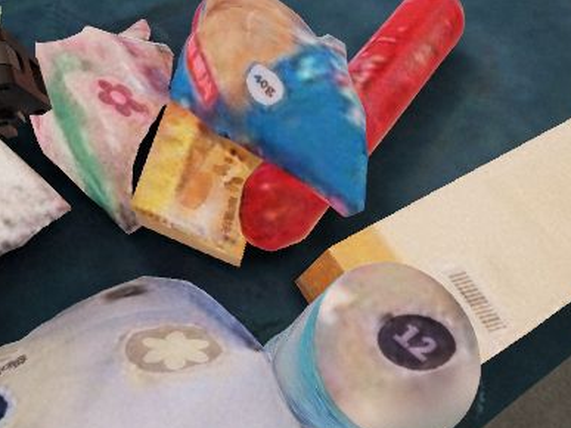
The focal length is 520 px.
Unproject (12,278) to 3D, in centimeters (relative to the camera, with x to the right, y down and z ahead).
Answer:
(-15.0, 3.5, 27.6)

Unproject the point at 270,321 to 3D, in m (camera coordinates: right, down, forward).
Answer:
(-0.009, 0.060, 0.293)

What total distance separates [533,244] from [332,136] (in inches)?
4.40

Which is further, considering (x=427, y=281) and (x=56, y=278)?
(x=56, y=278)

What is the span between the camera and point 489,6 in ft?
1.36

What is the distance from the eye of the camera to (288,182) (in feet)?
0.90

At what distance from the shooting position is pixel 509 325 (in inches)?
9.56

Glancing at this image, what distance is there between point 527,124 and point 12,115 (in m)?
0.33

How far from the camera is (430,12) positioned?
33.7cm

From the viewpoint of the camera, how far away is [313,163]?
273 millimetres

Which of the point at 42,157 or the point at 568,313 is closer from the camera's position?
the point at 42,157

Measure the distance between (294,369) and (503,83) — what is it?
30.3cm

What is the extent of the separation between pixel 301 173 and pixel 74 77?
0.448ft

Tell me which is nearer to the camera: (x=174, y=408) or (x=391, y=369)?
(x=391, y=369)

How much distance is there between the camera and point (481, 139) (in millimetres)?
365

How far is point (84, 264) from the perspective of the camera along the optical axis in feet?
0.94

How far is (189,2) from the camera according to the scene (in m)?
0.37

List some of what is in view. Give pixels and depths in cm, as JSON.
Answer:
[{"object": "long red package", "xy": [402, 62], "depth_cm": 31.8}]
